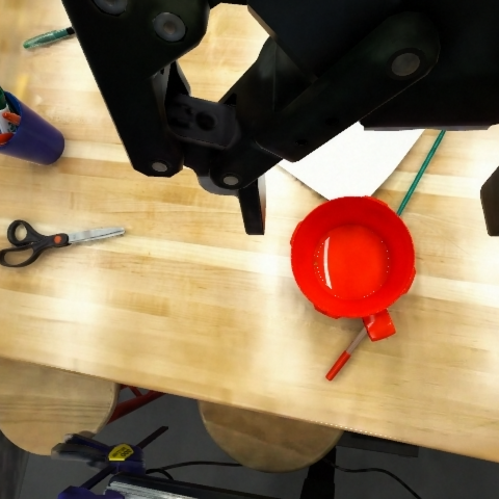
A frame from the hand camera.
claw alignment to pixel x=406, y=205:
12.2 centimetres to the right; 18.7 centimetres up.
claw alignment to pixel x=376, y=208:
7.1 centimetres to the right; 15.7 centimetres up.
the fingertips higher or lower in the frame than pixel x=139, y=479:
Higher.
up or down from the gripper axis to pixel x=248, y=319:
Up.
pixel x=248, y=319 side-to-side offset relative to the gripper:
8.5 centimetres to the left.
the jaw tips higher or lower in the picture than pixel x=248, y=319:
Higher.
